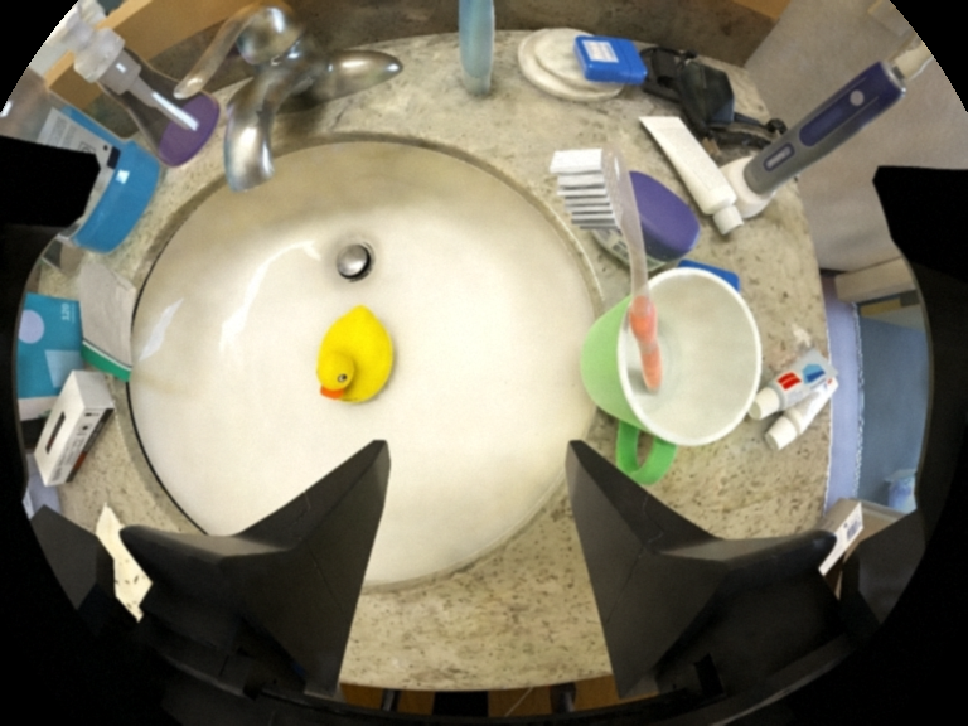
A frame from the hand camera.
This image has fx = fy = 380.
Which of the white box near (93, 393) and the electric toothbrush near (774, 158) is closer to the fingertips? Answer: The electric toothbrush.
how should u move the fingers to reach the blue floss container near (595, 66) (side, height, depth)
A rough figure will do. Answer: Right: 8 cm / up: 19 cm / forward: 18 cm.
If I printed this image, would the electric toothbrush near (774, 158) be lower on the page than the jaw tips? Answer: No.
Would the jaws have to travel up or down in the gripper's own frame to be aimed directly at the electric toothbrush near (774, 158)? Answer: Up.
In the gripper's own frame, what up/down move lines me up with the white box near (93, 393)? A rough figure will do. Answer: Down: 3 cm.
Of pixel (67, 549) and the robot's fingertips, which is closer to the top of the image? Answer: The robot's fingertips.
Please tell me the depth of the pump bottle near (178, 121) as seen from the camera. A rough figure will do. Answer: ~19 cm.
